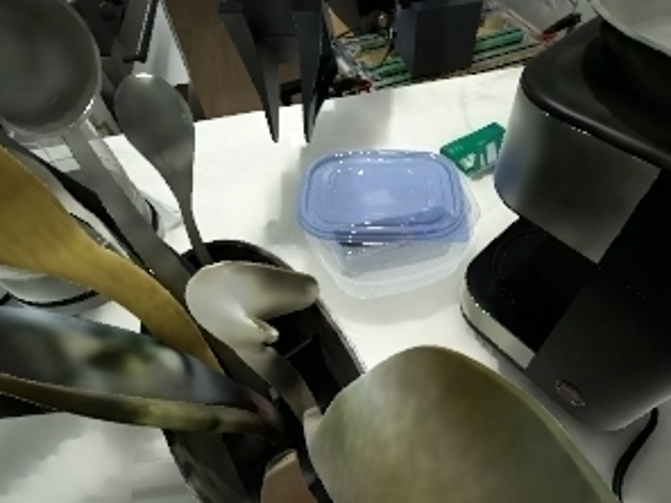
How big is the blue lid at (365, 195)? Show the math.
True size ~ 15.7 cm
Edge pixels: (299, 195), (464, 195)
Size in the image = 464 - 299 = 165 px
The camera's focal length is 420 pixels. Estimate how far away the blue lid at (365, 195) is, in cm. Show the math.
Distance from the camera = focal length * true size / size in the image = 420 * 15.7 / 165 = 40.0 cm
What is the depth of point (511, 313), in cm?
34.9
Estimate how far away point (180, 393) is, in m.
0.242
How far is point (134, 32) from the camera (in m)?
1.239
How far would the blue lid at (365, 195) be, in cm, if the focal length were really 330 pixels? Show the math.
Distance from the camera = focal length * true size / size in the image = 330 * 15.7 / 165 = 31.4 cm
